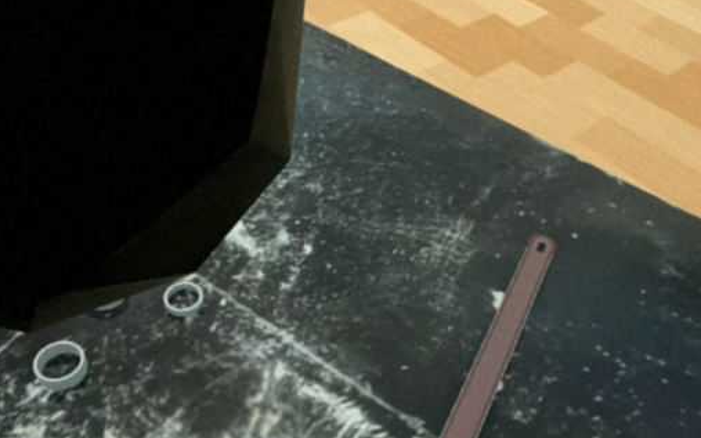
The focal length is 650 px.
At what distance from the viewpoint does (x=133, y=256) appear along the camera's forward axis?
1.8 cm

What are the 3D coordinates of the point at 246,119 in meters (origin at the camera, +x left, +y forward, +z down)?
(0.004, 0.023, -0.003)

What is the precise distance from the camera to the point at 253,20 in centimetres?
2.4

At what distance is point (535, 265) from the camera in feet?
1.152

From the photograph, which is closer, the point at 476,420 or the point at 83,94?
the point at 83,94

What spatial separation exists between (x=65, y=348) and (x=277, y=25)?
0.995ft

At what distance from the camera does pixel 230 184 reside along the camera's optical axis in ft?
0.064

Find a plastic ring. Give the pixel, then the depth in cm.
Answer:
[46,353], 28.3 cm

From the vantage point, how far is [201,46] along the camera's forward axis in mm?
25

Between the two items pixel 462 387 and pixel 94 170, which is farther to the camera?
pixel 462 387

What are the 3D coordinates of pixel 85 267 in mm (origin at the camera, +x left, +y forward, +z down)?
(9, 22, 2)

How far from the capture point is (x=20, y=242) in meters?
0.023

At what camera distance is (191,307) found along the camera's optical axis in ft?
1.011

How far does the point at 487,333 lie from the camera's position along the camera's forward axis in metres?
0.316
